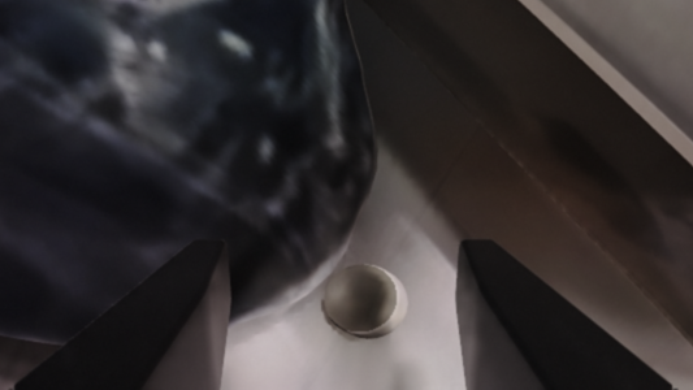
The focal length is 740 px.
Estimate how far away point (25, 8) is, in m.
0.124
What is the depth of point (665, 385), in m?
0.063
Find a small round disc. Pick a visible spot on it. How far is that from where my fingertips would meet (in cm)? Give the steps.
Where the fingertips would meet: at (343, 273), depth ~ 9.8 cm
Small round disc: at (349, 293), depth ~ 13.4 cm
Ahead = object depth - fingertip depth = 13.4 - 9.8 = 3.6 cm
Right of the fingertips ~ 0.1 cm
Down from the fingertips ~ 1.2 cm
Distance = sqrt(ahead**2 + right**2 + down**2) = sqrt(3.6**2 + 0.1**2 + 1.2**2) = 3.8 cm
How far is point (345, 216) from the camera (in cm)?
13.7
